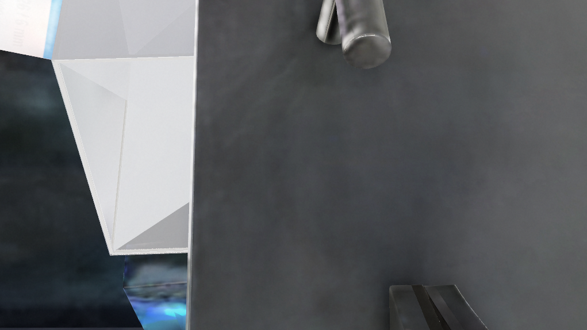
Please tell me the depth of point column 375, row 191 as seen from the camera. Measure in inches.

7.9in

which of point column 367, row 284 and point column 531, row 105 does the camera see from farther away

point column 531, row 105

Can you measure point column 521, row 79 to point column 367, row 284? Measure in inches.

3.6in

What is the depth value of point column 344, row 302? Measure in inches.

7.1in

Estimate depth: point column 392, row 77. Measure in inches.

9.0in

Is distance camera to point column 330, row 321 smaller than 3.6in?

no

In this picture, how far from the camera is point column 521, row 79? Measure in inches.

9.3in

